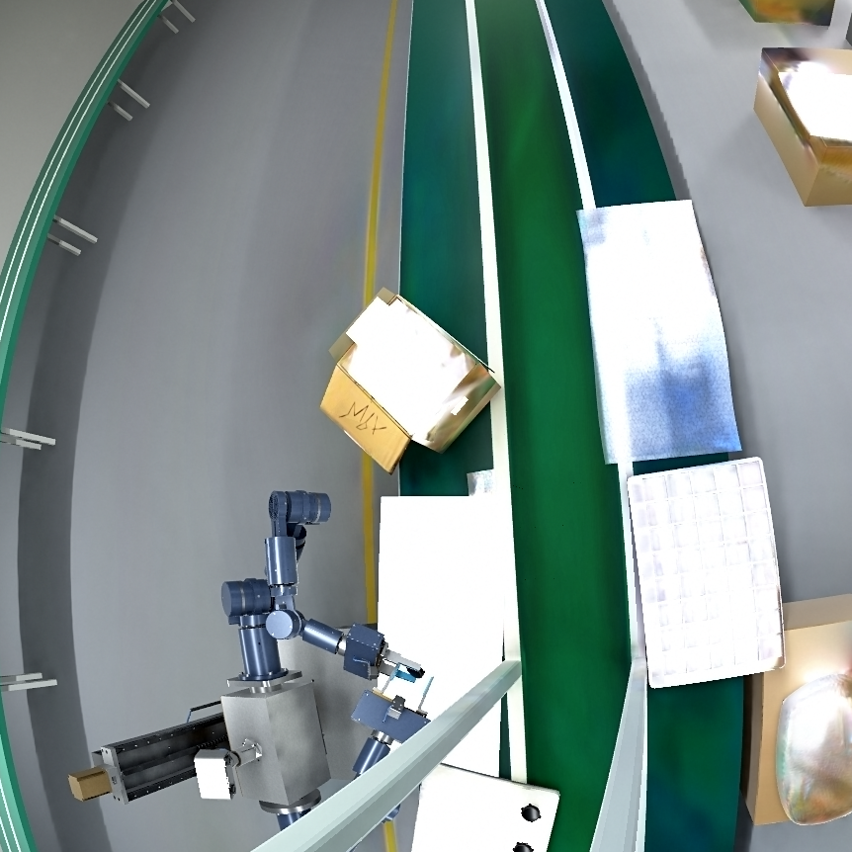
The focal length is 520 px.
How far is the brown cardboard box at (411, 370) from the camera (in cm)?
122.7
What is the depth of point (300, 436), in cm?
220.6
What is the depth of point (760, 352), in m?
1.681
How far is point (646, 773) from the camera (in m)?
1.029
